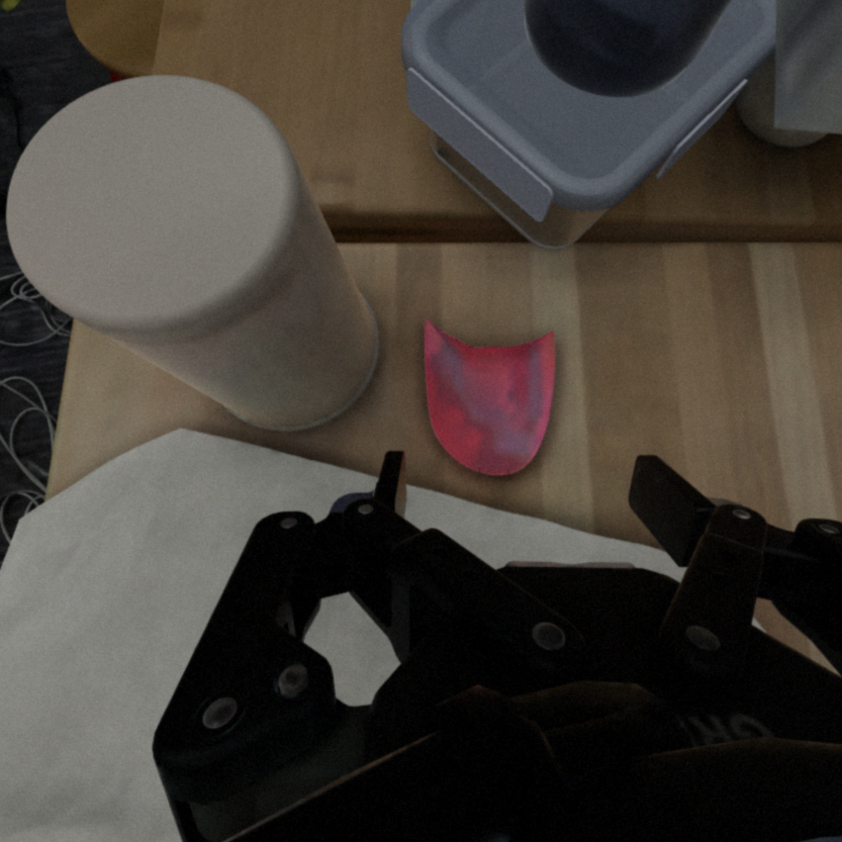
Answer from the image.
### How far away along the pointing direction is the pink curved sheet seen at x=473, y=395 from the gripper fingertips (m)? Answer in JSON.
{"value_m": 0.066}

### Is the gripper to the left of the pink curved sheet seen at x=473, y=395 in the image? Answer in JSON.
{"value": false}

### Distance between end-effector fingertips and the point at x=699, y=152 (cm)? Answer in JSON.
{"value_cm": 24.5}

